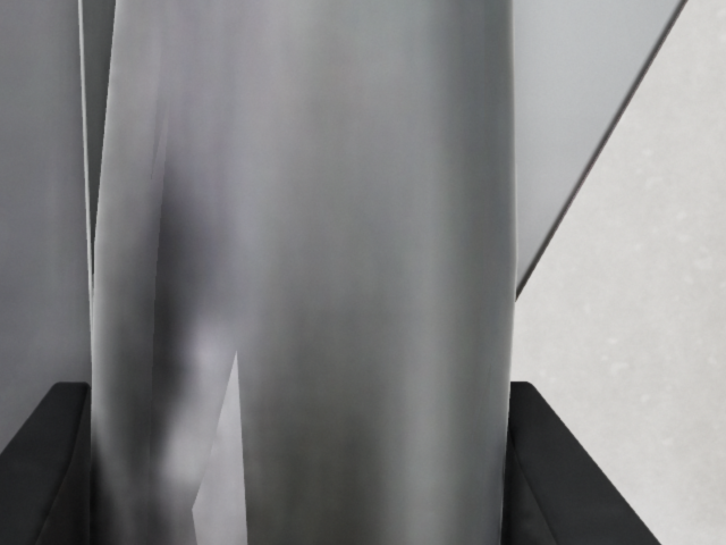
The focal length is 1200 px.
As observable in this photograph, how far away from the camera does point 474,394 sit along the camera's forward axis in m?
0.125

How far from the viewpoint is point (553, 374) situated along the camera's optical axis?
1025 mm

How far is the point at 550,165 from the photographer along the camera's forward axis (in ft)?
0.539

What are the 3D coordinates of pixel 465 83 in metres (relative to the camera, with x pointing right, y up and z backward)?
(0.010, 0.018, -0.116)

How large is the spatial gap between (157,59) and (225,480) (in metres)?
0.041

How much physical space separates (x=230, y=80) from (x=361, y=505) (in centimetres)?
4.4

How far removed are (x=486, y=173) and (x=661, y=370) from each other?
37.12 inches

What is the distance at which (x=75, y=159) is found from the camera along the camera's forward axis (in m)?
0.162

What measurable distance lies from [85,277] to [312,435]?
0.207ft

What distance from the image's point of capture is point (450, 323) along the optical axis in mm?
121

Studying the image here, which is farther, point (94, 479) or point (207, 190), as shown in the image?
point (94, 479)

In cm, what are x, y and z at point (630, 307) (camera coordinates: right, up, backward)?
(22.1, -2.9, -101.1)

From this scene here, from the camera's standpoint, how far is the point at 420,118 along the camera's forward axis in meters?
0.114

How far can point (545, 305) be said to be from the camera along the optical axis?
39.68 inches

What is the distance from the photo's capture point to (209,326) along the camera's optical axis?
0.366 ft

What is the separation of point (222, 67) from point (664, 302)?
94.1 centimetres

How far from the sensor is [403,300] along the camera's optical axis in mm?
117

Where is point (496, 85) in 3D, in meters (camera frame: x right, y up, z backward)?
(0.013, 0.018, -0.120)
